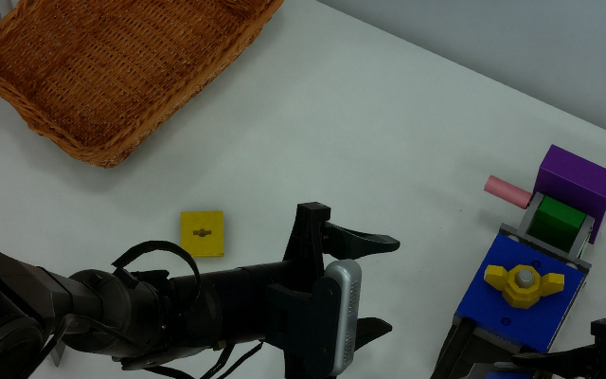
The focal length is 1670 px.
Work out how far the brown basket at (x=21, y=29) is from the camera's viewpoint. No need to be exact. The depth of the brown basket at (x=21, y=29) is 1.7 m.
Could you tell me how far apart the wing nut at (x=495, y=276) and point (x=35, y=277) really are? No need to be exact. As the crow flies, the wing nut at (x=495, y=276) to point (x=35, y=277) is 0.6 m.
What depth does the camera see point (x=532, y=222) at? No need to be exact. By my estimate, point (x=532, y=222) is 1.6 m from the camera.
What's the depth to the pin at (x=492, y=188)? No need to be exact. The camera depth at the pin at (x=492, y=188) is 1.6 m.
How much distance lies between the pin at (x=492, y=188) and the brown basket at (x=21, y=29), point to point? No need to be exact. Between the pin at (x=492, y=188) and the brown basket at (x=21, y=29), the distance is 0.5 m.
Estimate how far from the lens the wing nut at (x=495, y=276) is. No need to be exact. Looking through the camera, the wing nut at (x=495, y=276) is about 1.5 m away.
